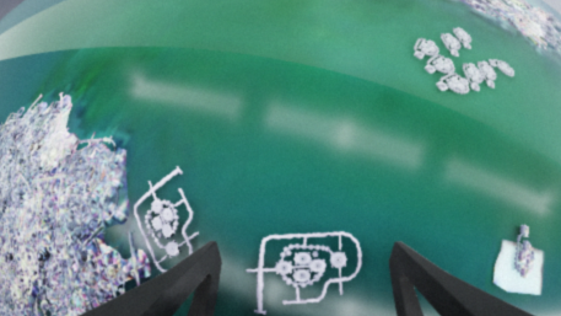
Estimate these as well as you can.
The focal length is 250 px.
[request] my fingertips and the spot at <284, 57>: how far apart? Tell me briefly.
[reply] Close to 14.0 centimeters.
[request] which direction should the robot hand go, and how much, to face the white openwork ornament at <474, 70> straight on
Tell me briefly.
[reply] Just 15.0 centimeters right and 8.2 centimeters up.
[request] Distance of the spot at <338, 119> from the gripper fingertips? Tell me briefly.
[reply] Around 8.4 centimeters to the spot at <338, 119>.
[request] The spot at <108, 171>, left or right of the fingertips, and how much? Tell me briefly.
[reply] Looks like 13.0 centimeters left.
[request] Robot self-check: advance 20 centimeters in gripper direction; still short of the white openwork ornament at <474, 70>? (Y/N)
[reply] N
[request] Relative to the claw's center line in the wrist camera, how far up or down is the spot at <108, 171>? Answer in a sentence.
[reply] Offset is 2.2 centimeters up.
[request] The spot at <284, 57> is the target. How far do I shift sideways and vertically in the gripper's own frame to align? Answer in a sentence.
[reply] Move 1.5 centimeters left and 7.8 centimeters up.
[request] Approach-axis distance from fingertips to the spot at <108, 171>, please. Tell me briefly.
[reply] 4.0 centimeters forward.
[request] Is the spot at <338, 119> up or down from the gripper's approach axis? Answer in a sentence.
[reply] The gripper should go up.
